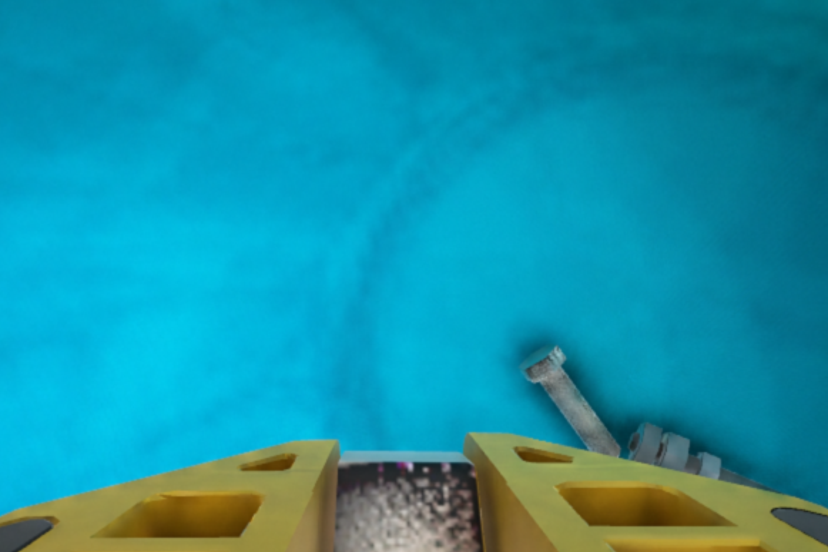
1. Does the bolt @ (536, 370) appear on the right-hand side relative to the gripper?
Yes
2. How far away along the pointing direction is the bolt @ (536, 370) from the gripper fingertips, in centimeters?
10.1
